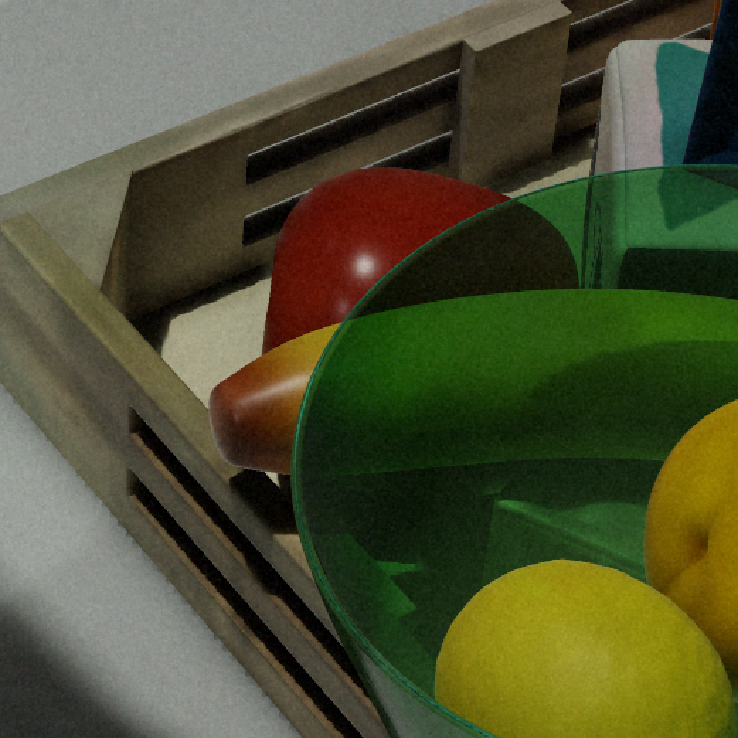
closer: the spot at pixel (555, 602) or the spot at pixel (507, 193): The spot at pixel (555, 602).
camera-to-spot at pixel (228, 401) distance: 66.6 cm.
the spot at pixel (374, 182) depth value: 72.8 cm.
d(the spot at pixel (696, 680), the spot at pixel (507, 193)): 26.4 cm.
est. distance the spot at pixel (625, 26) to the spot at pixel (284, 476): 16.6 cm.
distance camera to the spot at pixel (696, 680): 59.7 cm.
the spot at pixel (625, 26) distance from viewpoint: 84.4 cm.
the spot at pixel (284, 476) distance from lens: 76.2 cm.
